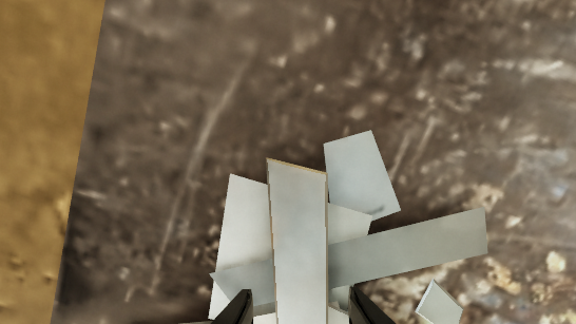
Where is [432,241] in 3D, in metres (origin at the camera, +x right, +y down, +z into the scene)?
(0.071, 0.039, 0.126)

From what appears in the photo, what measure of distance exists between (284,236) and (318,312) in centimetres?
4.1

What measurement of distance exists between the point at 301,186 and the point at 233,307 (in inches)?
2.20

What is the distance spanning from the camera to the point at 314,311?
12.8 centimetres

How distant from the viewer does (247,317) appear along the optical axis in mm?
95

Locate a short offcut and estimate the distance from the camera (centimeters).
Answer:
(440,303), 14.3 centimeters

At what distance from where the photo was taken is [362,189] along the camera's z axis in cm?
12.7

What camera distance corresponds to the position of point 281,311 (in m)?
0.13

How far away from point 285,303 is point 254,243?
1.31 inches

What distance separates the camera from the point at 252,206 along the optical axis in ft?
0.42

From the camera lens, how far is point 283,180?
0.404 feet

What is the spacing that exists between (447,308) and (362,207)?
80mm

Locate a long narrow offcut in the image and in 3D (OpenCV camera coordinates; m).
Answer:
(376, 252), at (0.044, 0.046, 0.129)

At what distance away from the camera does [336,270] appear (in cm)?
13.1

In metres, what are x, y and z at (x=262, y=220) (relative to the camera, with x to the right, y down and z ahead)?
(-0.013, 0.029, 0.130)

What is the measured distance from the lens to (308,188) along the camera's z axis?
121 millimetres
